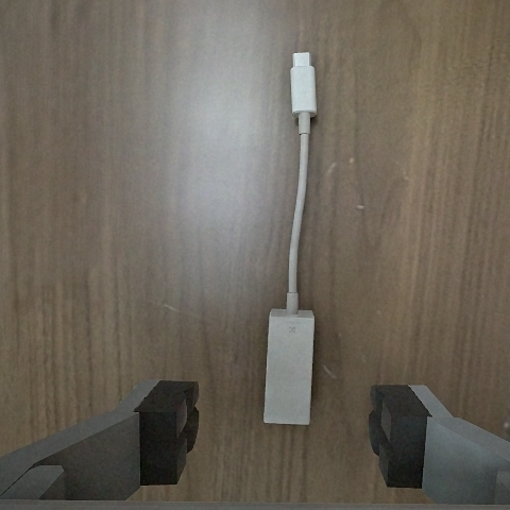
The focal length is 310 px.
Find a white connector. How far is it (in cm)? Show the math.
Position in the image: (296, 388)
Edges: (286, 423), (304, 53)
Size in the image = sqrt((304 - 286)**2 + (423 - 53)**2) = 370 px
Actual size ~ 16.5 cm
Distance from the camera = focal length * actual size / size in the image = 310 * 16.5 / 370 = 13.8 cm
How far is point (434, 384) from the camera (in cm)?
15.6
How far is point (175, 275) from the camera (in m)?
0.148
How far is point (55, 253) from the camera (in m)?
0.146
